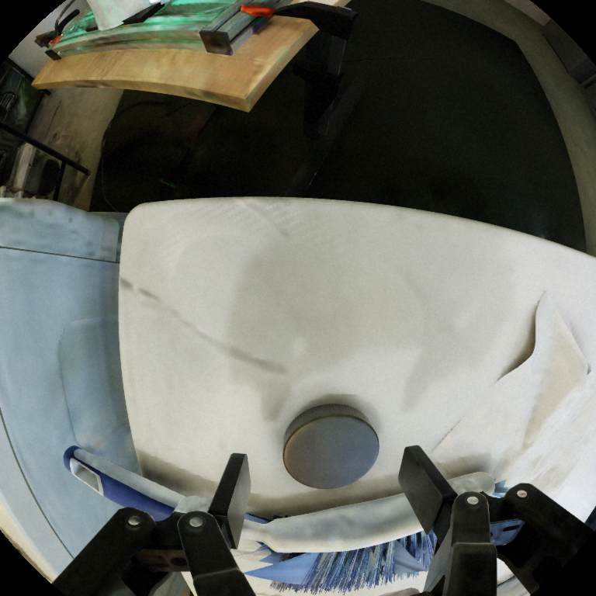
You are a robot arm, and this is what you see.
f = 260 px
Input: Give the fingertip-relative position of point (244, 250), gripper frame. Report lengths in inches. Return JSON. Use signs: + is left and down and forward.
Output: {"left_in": 1.5, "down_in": -3.8, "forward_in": 0.9}
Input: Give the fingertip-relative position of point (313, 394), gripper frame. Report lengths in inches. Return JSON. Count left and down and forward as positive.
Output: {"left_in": 0.2, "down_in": -1.0, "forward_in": 1.0}
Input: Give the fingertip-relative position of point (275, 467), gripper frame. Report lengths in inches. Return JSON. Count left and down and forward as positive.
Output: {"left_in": 1.0, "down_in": 1.0, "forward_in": 1.0}
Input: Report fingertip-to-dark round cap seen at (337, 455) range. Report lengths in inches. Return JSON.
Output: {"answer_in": 0.7}
